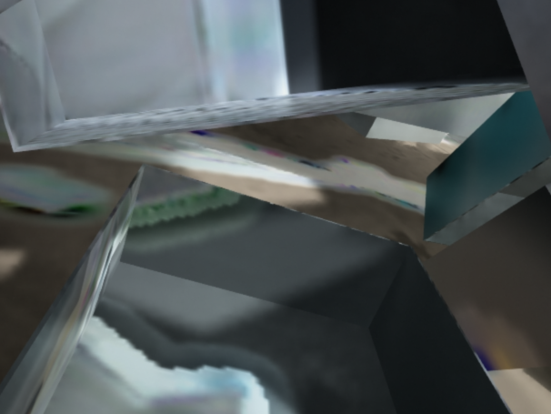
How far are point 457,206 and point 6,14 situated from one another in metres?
0.249

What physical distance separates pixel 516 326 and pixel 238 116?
12.0cm

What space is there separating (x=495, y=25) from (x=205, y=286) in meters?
0.172

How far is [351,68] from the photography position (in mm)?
203

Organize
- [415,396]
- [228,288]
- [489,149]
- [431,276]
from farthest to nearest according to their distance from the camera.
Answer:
[489,149]
[228,288]
[431,276]
[415,396]

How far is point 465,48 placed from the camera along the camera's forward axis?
20.4 centimetres

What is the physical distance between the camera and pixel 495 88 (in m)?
0.166

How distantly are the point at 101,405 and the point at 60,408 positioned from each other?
0.038ft

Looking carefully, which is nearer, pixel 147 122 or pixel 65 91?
pixel 147 122

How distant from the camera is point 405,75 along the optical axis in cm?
20.6

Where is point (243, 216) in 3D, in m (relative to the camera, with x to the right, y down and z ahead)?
(-0.014, 0.004, 0.217)

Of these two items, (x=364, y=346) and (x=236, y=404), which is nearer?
(x=236, y=404)

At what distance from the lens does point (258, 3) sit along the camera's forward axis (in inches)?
7.54

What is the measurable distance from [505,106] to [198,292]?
188 mm

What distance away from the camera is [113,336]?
18.1 cm

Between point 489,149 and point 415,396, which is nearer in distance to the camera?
point 415,396

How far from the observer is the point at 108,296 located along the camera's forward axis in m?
0.200

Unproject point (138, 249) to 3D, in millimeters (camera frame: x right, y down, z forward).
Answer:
(-61, 19, 222)

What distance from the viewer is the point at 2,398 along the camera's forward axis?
9.3 cm

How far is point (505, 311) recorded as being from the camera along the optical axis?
16.9 cm

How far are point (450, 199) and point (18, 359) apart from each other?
0.881ft

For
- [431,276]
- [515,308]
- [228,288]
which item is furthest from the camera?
[228,288]

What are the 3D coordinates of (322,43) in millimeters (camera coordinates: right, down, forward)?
(19, -67, 199)
